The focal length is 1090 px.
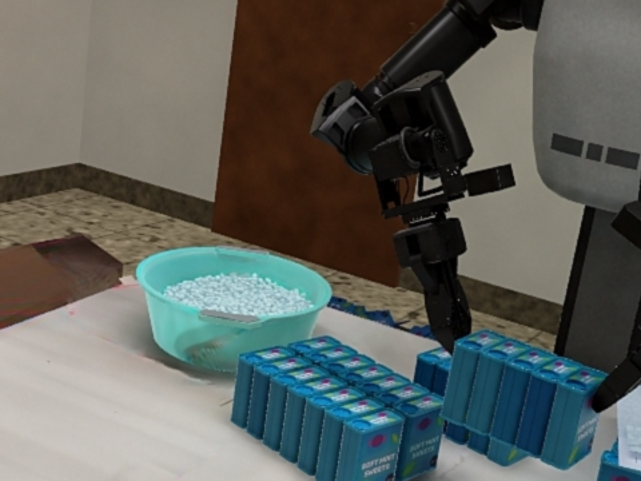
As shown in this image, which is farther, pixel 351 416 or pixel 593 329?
pixel 593 329

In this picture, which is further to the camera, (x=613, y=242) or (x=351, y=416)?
(x=613, y=242)

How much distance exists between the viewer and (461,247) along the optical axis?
4.477 feet

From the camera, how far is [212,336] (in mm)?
1656

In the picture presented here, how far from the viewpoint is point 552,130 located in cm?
158.4

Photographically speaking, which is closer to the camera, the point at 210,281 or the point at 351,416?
the point at 351,416

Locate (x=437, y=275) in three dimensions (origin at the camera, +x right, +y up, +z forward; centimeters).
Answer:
(14.5, -4.4, 134.9)

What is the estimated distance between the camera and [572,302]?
1.857m

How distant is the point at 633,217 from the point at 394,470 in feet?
1.544

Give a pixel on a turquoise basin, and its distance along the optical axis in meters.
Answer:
[242, 334], 1.653 meters

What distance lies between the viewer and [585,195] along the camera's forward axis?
1578mm

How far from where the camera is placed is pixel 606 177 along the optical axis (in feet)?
5.082

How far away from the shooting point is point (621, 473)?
134.8 cm

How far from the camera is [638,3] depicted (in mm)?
1476

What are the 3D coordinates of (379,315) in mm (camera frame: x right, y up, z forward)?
(130, -165, 2378)

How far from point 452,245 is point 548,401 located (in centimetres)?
22.5

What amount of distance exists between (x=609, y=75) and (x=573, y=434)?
53.5cm

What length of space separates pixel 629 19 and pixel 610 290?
0.514 metres
